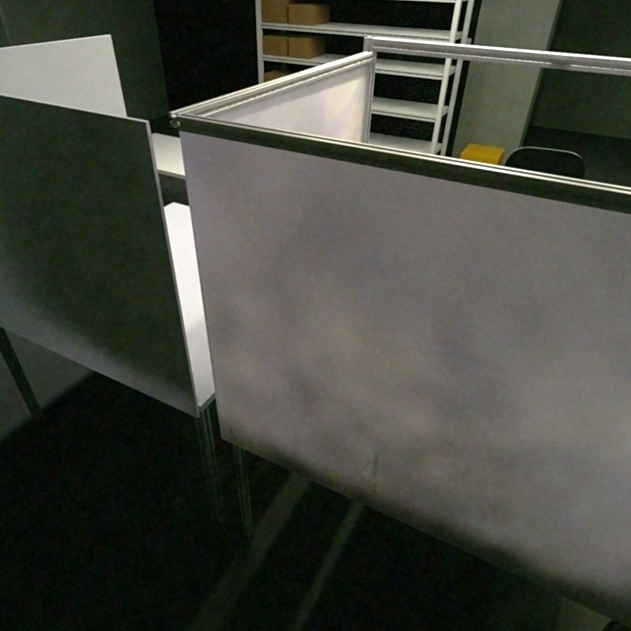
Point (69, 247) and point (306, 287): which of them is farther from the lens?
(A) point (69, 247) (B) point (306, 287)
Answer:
(A) point (69, 247)
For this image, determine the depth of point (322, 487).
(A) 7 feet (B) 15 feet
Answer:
(A) 7 feet
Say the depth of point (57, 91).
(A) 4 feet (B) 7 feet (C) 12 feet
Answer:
(B) 7 feet
